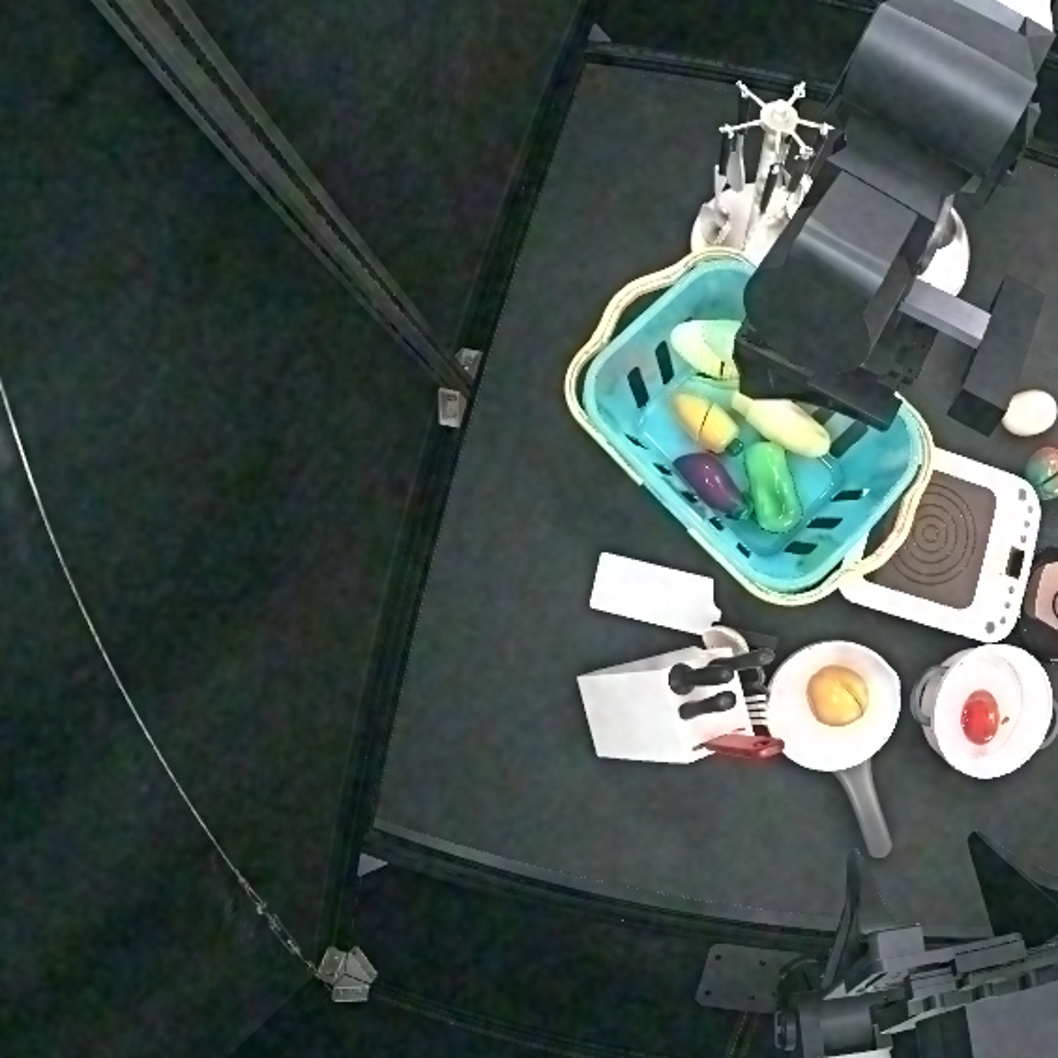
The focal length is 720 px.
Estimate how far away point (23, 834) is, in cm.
19.4
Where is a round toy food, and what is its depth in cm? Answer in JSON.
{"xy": [839, 706], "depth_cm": 53.5}
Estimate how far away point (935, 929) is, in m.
0.53
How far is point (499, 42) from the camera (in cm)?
55.7
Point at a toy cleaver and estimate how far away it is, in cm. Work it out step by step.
Location: (667, 598)
Opposite edges: (681, 630), (695, 574)
Size in the image = sqrt((695 - 681)^2 + (630 - 574)^2) = 58 px
Actual size ≈ 5.0 cm
Distance from the camera = focal length * actual size / size in the image = 720 * 5.0 / 58 = 62.1 cm
